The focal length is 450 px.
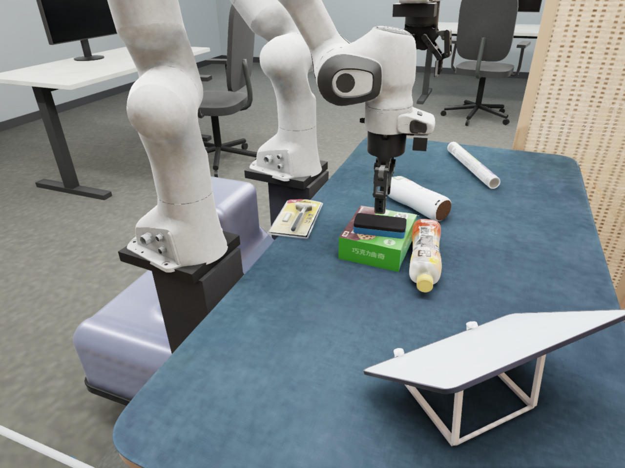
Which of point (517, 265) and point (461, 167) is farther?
point (461, 167)

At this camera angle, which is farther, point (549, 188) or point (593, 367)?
point (549, 188)

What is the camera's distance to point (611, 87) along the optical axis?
1.39m

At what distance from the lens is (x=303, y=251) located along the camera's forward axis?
39.67 inches

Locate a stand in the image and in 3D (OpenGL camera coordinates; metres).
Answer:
[455,431], at (0.185, -0.256, -0.578)

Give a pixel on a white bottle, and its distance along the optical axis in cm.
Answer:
[420,199], 111.9 cm

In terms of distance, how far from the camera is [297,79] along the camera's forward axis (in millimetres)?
1157

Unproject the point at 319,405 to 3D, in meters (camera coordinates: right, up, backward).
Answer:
(0.010, -0.251, -0.653)

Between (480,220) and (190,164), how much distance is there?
0.72 metres

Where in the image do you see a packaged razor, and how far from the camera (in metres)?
(292, 225), 1.067 metres

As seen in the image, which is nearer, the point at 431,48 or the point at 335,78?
the point at 335,78

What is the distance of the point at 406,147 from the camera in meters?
1.58

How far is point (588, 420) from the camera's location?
2.051 ft

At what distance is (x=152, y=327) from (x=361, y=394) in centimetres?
84.6

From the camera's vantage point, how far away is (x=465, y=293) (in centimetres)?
87.3

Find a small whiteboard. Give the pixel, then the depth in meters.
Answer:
(528, 332), 0.598 meters

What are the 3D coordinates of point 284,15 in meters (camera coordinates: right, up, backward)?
(-0.073, 0.572, -1.166)

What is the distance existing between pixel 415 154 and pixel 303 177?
444 millimetres

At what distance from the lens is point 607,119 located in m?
1.44

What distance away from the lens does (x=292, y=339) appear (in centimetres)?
77.0

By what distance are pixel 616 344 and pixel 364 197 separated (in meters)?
0.68
